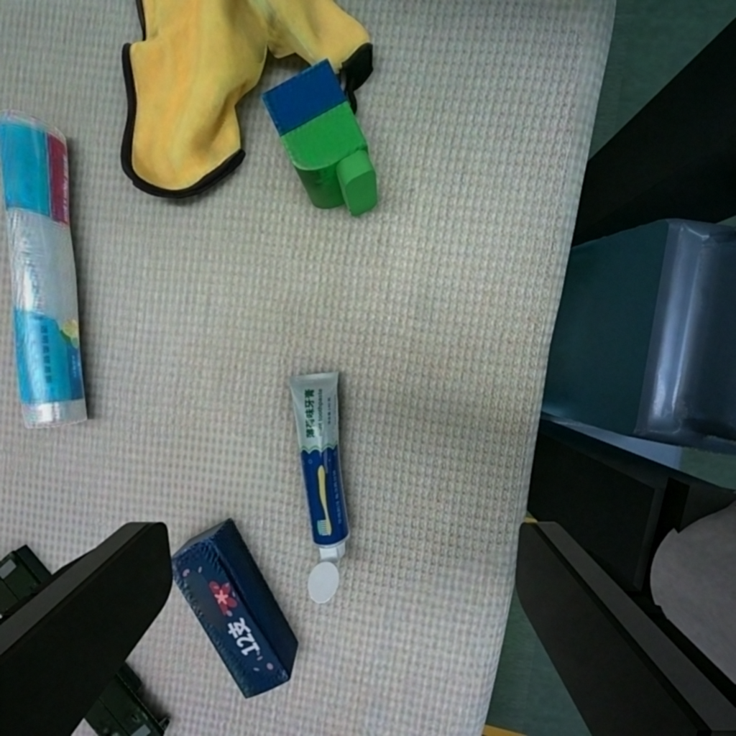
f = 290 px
Q1. depth from camera for the dark blue box seen at (265,665)
A1. about 28 cm

Q2. Distance from camera to the blue green block seen at (295,104): does it exceed 50 cm?
A2. no

Q3. How far from the camera would you say the toothpaste tube seen at (321,392) is?
A3. about 29 cm

Q4. So how far is the dark blue box seen at (265,665) from the toothpaste tube seen at (321,392)?
A4. about 28 cm

Q5. Camera distance of the point at (246,195)?
A5. about 31 cm

Q6. What is the distance between the blue green block seen at (295,104) and the point at (256,286), measured point to point?
A6. about 16 cm

Q7. How far does the point at (256,286) lie from the point of view of this shot?
A7. about 31 cm

